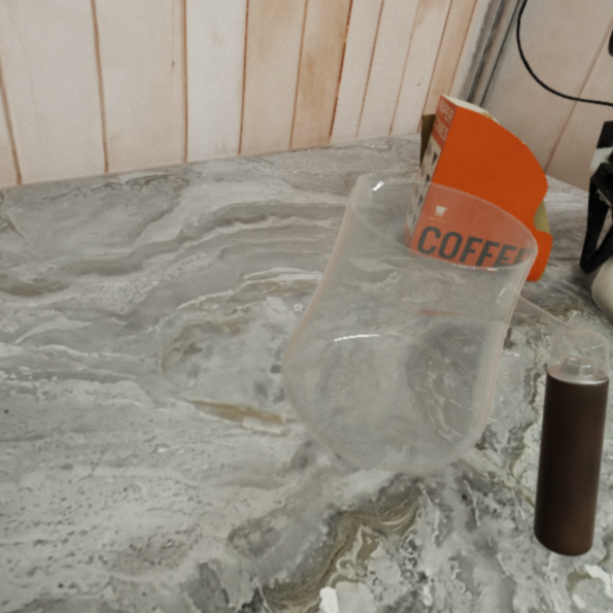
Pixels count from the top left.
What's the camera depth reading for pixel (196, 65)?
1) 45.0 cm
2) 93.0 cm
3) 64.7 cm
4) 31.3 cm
1) 45.0 cm
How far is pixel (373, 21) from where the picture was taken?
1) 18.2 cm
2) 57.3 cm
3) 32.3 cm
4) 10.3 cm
2) 57.3 cm
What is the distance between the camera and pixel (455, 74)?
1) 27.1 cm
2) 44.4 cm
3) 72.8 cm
3) 72.8 cm
